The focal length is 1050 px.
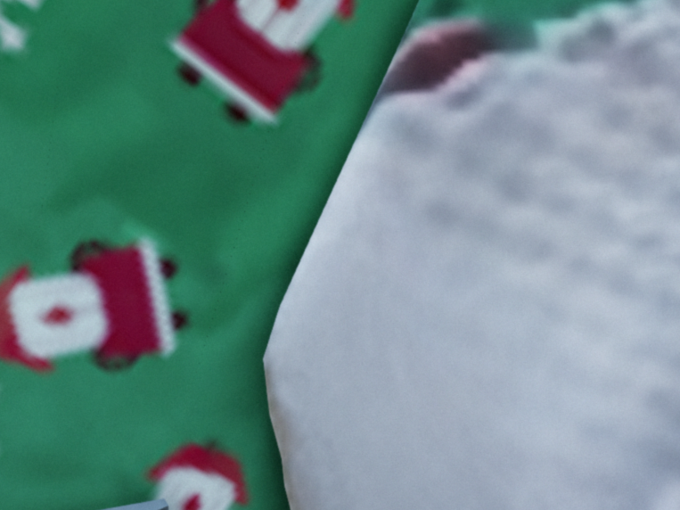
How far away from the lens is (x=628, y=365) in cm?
12.5

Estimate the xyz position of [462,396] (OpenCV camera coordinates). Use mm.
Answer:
(14, 16, 122)

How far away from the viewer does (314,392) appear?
0.12 m

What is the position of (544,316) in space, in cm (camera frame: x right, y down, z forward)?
(2.4, 0.7, 12.1)

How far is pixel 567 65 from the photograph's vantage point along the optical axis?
4.49 inches

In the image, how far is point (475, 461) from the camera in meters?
0.12

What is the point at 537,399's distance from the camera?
0.12 metres

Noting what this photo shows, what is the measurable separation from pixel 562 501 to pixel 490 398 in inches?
0.69

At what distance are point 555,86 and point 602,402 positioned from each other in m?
0.04

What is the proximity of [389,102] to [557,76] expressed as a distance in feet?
0.06

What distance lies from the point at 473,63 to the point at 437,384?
0.04 meters

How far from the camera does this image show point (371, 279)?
11.6cm

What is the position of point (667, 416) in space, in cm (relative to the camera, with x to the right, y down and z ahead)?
(4.0, 2.0, 12.8)

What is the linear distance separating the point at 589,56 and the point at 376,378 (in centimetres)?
4.2

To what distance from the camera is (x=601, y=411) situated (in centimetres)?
12.6

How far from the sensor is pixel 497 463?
125mm

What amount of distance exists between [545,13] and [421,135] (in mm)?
18

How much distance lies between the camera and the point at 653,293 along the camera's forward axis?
0.405ft
